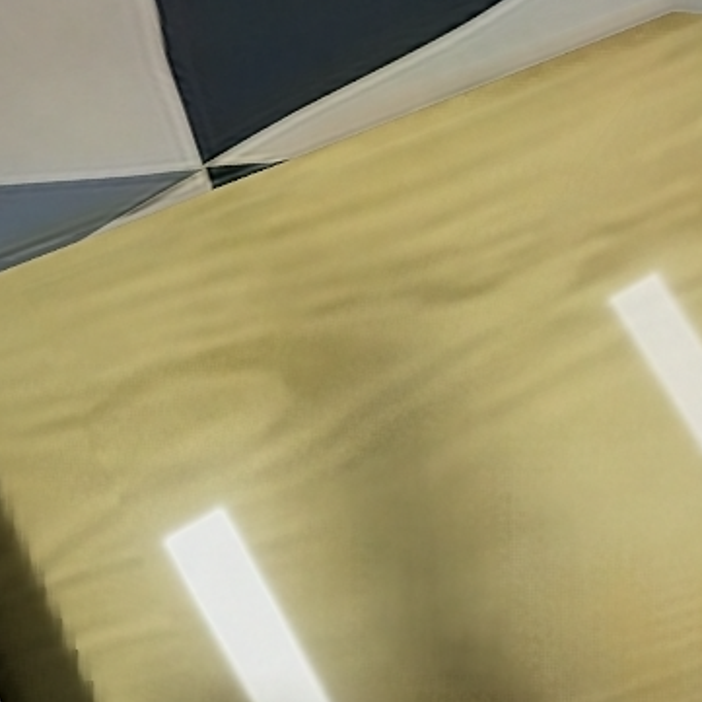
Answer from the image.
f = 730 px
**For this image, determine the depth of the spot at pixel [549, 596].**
Around 0.194 m.

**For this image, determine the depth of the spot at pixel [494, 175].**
Around 0.225 m.

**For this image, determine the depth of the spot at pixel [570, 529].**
Around 0.199 m.

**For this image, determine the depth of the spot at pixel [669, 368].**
Around 0.211 m.

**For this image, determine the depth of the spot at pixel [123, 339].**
Around 0.210 m.

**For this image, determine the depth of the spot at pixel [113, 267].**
Around 0.215 m.

